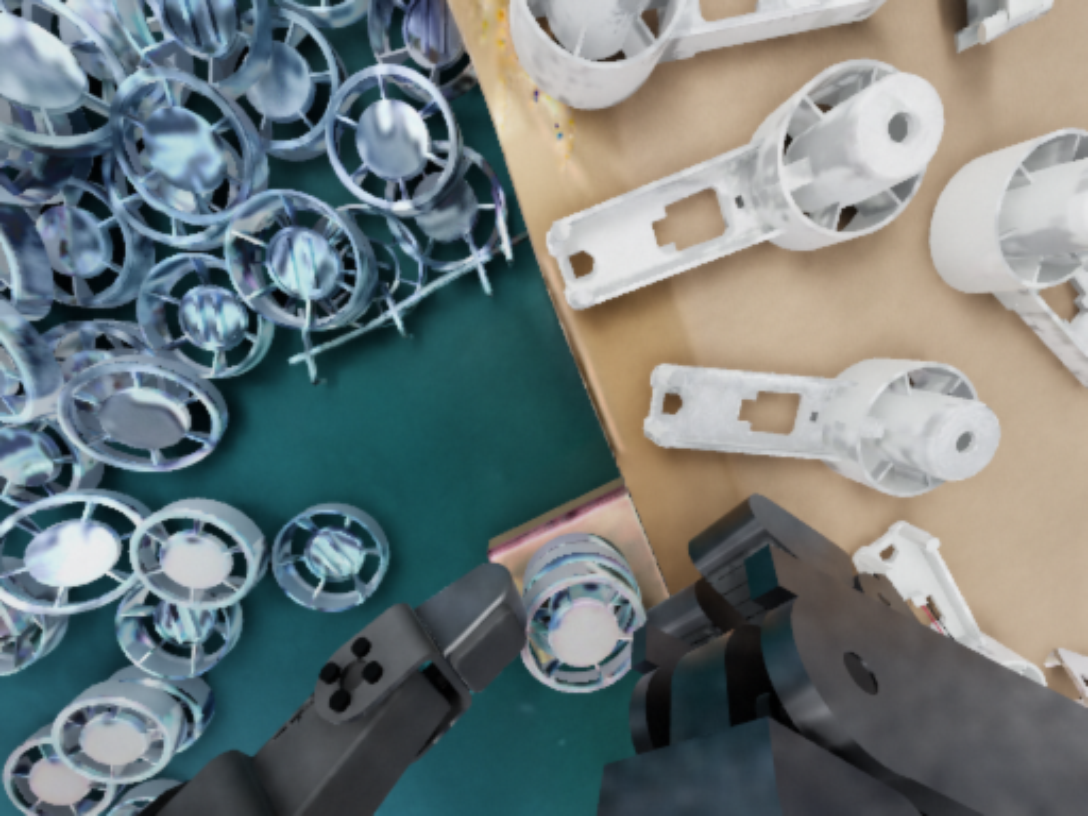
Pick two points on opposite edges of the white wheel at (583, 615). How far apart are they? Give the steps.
Real span ≈ 4.1 cm
Edge pixels: (581, 692), (586, 561)
Apparent span = √((586 - 581)² + (692 - 561)²) = 131 px
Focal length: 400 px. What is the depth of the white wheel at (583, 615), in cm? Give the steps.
Depth = focal length × real span / apparent span = 400 × 4.1 / 131 = 12.5 cm
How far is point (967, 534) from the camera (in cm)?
14.0
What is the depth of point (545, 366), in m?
0.145
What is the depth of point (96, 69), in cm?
11.7
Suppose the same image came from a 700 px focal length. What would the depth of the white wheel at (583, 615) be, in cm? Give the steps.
Depth = focal length × real span / apparent span = 700 × 4.1 / 131 = 21.9 cm
